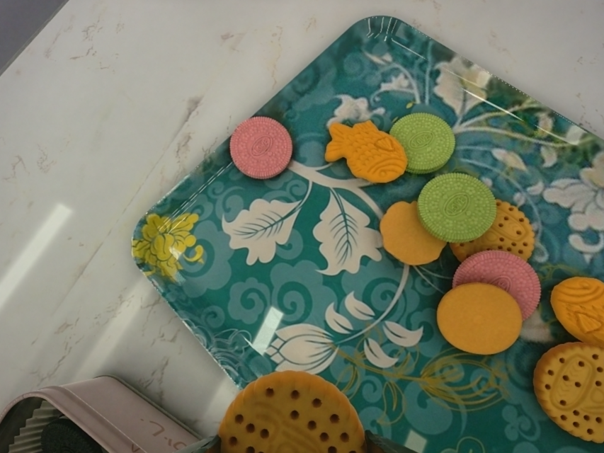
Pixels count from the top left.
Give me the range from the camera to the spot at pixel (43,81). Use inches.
Roughly 12.2 inches.
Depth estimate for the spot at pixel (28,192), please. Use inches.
Roughly 10.9 inches.
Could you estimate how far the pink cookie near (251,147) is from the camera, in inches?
Roughly 9.6 inches.
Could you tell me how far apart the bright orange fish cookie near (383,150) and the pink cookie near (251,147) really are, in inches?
Roughly 3.6 inches.
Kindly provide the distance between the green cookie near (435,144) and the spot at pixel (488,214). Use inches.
Roughly 2.4 inches.
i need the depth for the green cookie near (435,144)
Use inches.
Roughly 9.3 inches.
